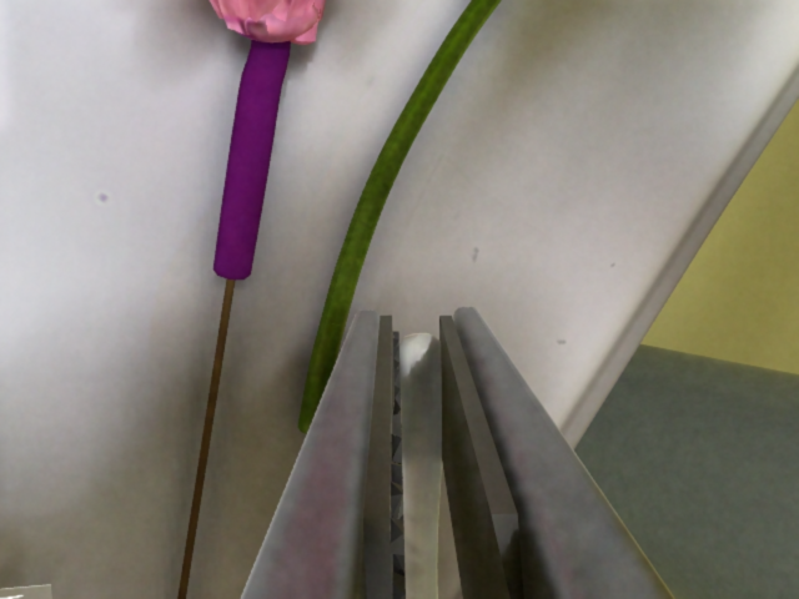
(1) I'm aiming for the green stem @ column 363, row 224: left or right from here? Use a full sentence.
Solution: The green stem @ column 363, row 224 is positioned to the gripper's left.
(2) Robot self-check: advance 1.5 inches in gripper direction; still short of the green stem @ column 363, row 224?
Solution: yes
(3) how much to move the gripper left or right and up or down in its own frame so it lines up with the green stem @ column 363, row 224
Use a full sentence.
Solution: The sideways and vertical offset from the gripper's axis to the green stem @ column 363, row 224 is 0.5 inches left and 0.7 inches up.
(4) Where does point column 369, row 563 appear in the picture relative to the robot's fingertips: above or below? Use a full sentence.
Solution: In the picture, point column 369, row 563 is below the robot's fingertips.
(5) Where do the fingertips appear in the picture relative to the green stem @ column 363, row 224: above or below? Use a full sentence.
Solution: In the picture, the fingertips are below the green stem @ column 363, row 224.
